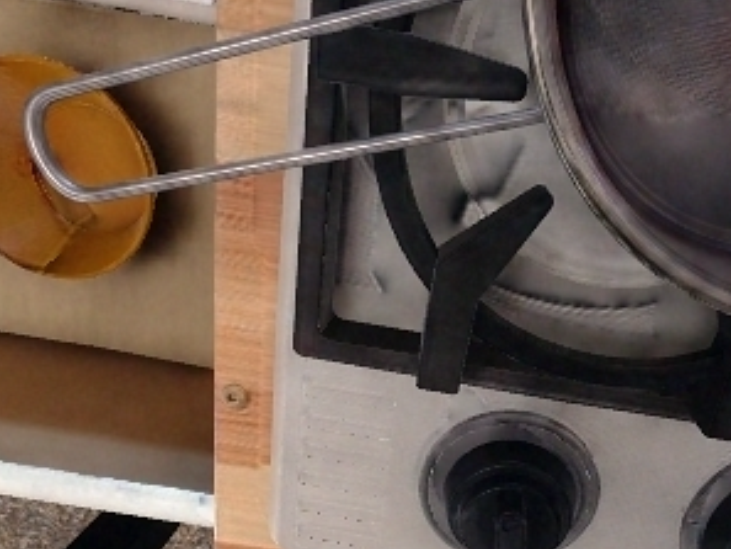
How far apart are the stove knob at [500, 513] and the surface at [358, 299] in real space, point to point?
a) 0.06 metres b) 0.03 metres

a)

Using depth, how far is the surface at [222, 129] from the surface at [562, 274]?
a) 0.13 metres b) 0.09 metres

b)

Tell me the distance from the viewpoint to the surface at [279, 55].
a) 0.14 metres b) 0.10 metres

a)

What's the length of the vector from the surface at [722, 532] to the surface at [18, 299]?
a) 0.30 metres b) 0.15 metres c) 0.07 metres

a)

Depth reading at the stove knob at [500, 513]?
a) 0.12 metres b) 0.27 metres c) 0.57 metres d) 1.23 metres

a)

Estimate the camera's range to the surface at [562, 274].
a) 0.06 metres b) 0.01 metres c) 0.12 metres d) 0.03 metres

c)

